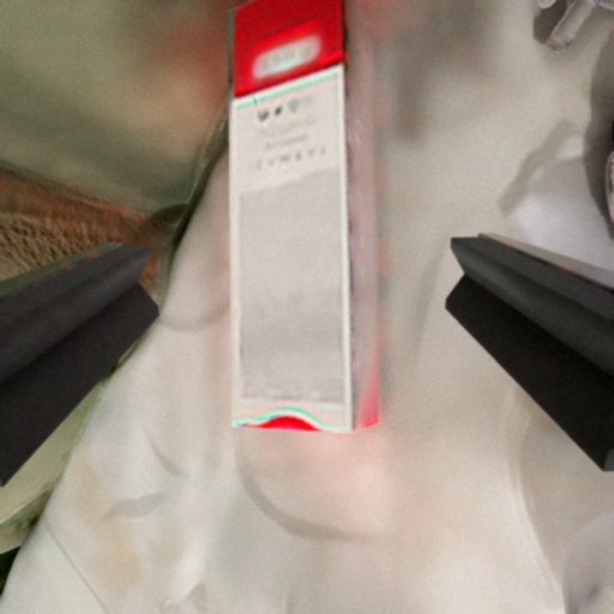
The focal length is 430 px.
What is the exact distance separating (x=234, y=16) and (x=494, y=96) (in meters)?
0.129

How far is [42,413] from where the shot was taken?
67mm

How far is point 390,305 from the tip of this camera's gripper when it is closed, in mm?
96

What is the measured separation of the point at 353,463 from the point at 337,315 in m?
0.089

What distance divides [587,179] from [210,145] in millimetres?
212

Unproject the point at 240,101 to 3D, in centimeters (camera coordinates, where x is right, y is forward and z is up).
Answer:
(-3.1, 20.1, 9.6)

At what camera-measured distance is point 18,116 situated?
20.7 cm

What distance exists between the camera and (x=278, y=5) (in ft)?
0.642

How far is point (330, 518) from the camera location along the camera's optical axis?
0.221m

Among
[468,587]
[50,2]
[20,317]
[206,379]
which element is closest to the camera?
[20,317]

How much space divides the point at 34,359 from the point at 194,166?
240 millimetres

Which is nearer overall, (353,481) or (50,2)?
(50,2)

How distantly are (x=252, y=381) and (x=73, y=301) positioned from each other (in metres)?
0.116

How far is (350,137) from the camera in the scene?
178 mm

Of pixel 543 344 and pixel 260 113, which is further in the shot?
pixel 260 113

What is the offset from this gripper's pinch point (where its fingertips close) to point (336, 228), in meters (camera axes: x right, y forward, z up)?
(0.014, 0.044, 0.020)

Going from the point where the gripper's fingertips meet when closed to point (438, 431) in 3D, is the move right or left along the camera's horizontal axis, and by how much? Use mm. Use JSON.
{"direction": "right", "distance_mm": 63}

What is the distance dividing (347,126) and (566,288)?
0.429 ft

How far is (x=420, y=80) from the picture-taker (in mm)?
215

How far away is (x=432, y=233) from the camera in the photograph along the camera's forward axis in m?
0.207

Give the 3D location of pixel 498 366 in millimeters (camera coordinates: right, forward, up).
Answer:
(85, 191, -26)

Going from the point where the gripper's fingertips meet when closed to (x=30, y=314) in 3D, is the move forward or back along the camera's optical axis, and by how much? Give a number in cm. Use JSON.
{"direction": "back", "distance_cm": 6.6}

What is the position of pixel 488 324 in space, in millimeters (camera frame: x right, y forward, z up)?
(40, 95, -4)

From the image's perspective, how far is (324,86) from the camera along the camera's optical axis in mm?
182

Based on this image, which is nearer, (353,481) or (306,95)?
(306,95)

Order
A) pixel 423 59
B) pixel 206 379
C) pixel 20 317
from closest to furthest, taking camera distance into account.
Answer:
pixel 20 317, pixel 423 59, pixel 206 379

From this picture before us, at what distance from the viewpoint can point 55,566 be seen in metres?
0.311
